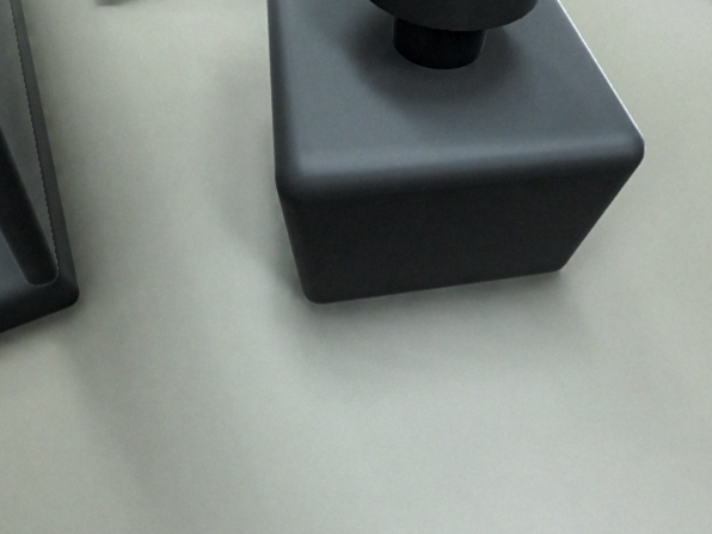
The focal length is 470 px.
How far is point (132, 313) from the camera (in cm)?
13.0
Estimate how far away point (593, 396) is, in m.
0.13
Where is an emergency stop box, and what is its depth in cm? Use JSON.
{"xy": [466, 66], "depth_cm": 10.8}
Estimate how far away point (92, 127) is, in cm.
16.6
